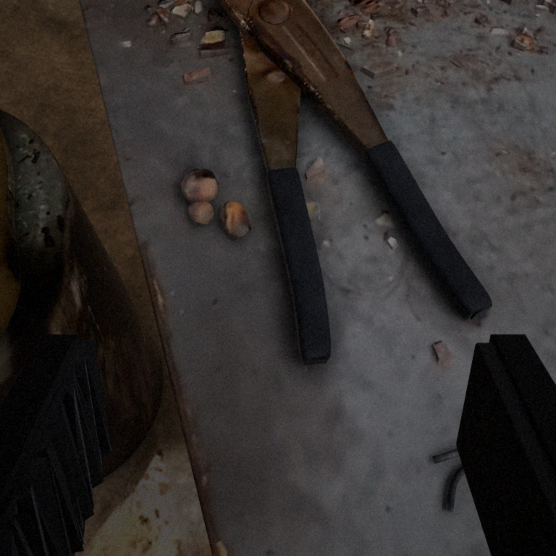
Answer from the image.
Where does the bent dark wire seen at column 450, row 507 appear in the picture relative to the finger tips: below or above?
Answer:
below
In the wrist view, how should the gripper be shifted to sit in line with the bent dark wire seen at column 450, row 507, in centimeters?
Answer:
5.6 to the right / 8.9 down
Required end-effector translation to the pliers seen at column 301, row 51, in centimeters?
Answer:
0.9 to the right / 2.6 up / 19.0 forward
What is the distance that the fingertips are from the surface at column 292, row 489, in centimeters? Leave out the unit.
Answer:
10.3
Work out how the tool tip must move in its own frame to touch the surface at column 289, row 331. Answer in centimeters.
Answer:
0.3 to the right / 5.6 down / 9.9 forward
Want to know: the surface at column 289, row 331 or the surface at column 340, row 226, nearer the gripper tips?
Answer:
surface at column 289, row 331
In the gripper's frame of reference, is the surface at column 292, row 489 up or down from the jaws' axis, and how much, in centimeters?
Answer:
8.8 down
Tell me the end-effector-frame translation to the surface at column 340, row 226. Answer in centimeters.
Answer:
2.4 to the right / 3.0 down / 13.5 forward
